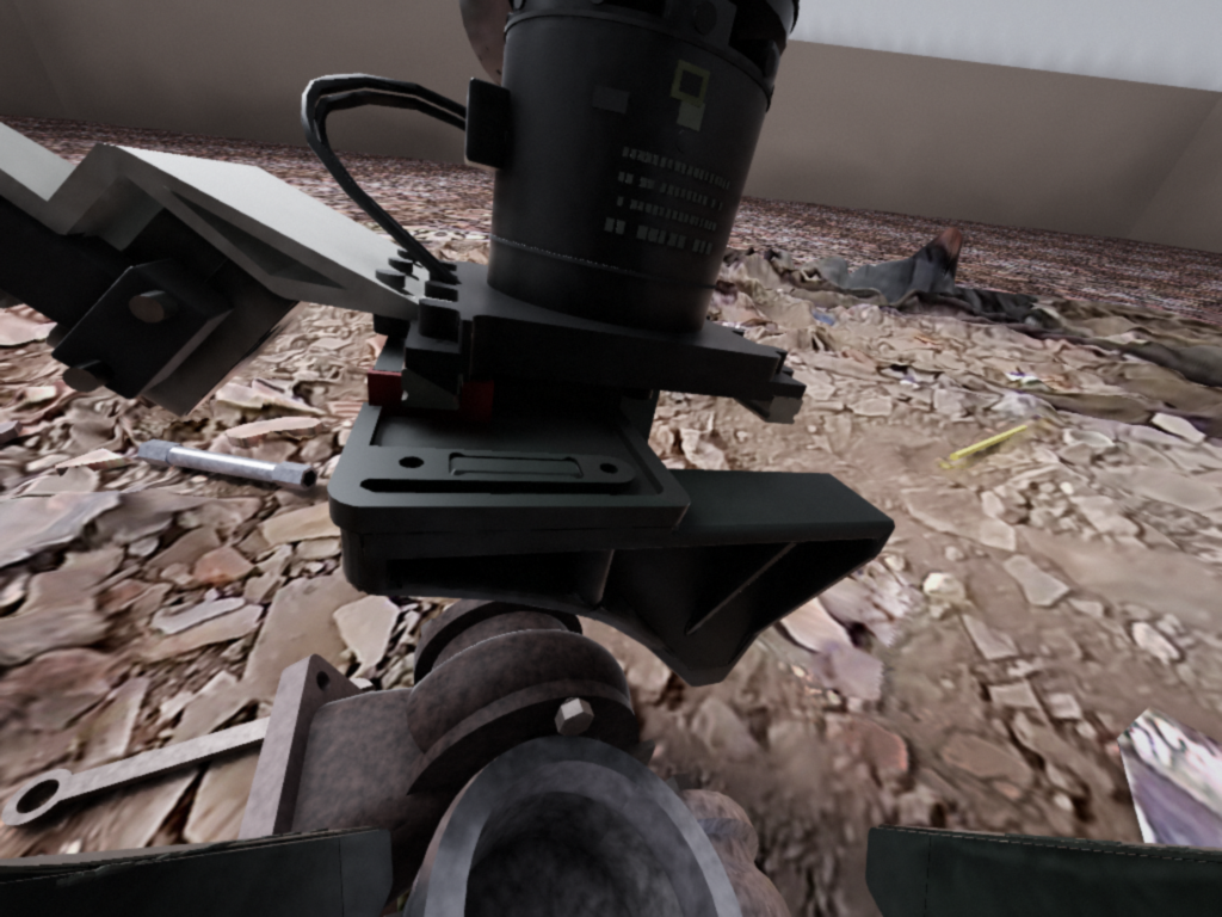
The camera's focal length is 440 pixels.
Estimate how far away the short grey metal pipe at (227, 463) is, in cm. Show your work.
Physical span ≈ 13.2 cm
Opposite edges: (138, 448), (317, 479)
Span in the image = √((317 - 138)² + (479 - 448)²) = 182 px
Depth = focal length × physical span / span in the image = 440 × 13.2 / 182 = 31.9 cm
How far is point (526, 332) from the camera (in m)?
0.080
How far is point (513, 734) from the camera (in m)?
0.137
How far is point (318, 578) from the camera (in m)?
0.268
